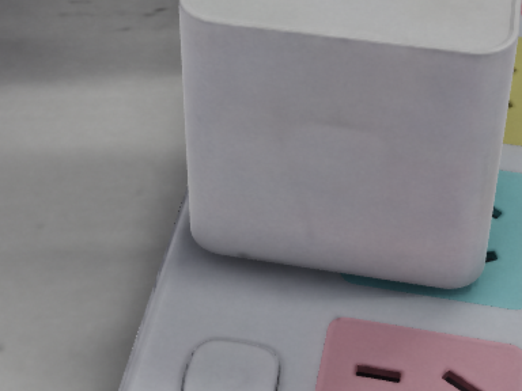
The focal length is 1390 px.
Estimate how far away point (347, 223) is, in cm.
24.1
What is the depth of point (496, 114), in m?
0.222
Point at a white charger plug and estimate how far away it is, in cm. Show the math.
Location: (317, 124)
Opposite edges: (182, 72), (505, 118)
Size in the image = sqrt((505 - 182)**2 + (118 - 72)**2) = 326 px
Actual size ~ 5.3 cm
Distance = focal length * actual size / size in the image = 1390 * 5.3 / 326 = 22.6 cm
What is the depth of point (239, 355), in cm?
23.7
